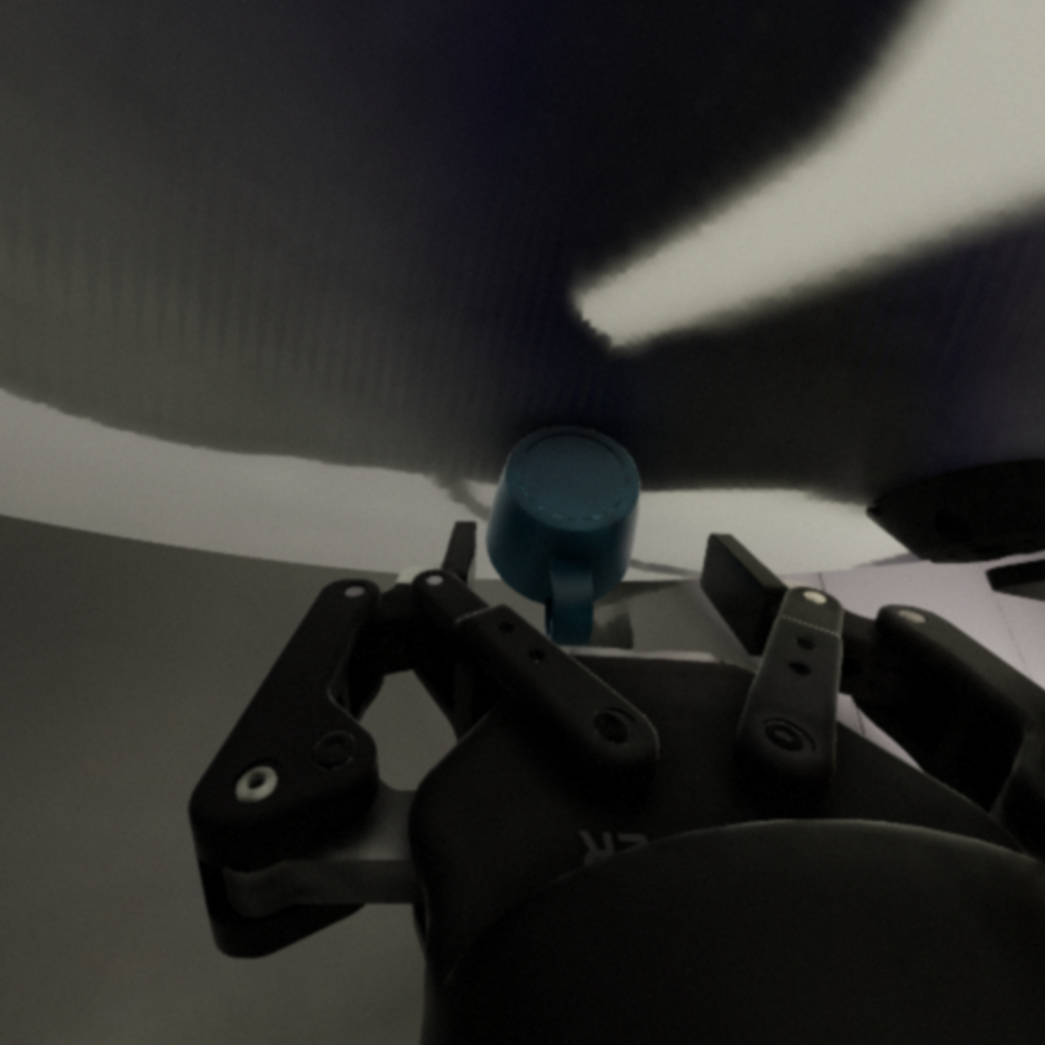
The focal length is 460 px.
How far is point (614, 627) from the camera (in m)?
0.92
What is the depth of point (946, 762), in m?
0.09
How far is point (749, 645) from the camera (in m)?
0.13
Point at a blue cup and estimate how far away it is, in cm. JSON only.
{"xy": [556, 553], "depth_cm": 14.7}
